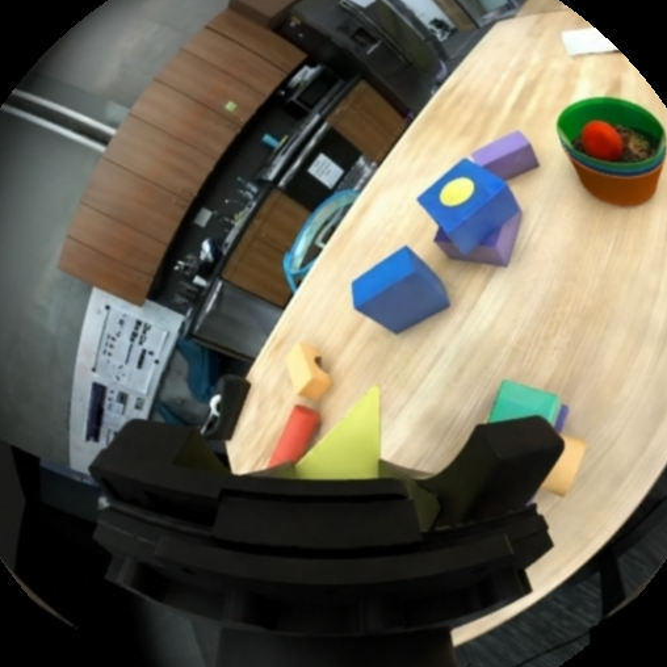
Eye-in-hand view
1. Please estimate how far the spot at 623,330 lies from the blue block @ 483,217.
About 157 millimeters
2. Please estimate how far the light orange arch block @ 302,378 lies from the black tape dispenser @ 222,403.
About 265 millimeters
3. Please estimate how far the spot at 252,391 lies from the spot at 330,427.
About 261 millimeters
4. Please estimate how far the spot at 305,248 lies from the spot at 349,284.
About 464 millimeters
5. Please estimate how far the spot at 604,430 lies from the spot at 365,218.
About 463 millimeters
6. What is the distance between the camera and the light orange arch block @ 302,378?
About 364 millimeters
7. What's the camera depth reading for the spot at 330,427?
About 349 millimeters
